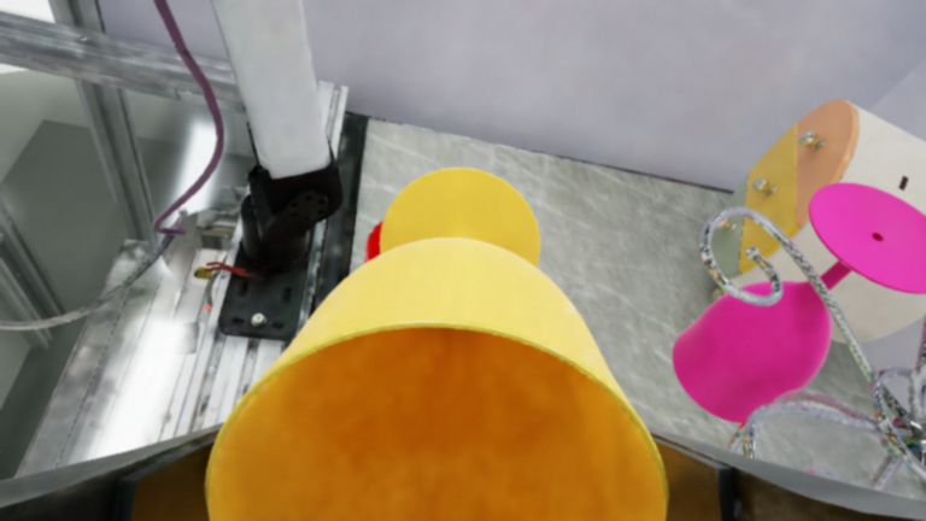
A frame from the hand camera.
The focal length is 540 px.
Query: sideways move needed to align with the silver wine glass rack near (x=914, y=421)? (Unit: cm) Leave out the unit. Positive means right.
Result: +20.2
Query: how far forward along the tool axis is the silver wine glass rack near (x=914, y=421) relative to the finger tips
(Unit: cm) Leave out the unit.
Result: 7.5
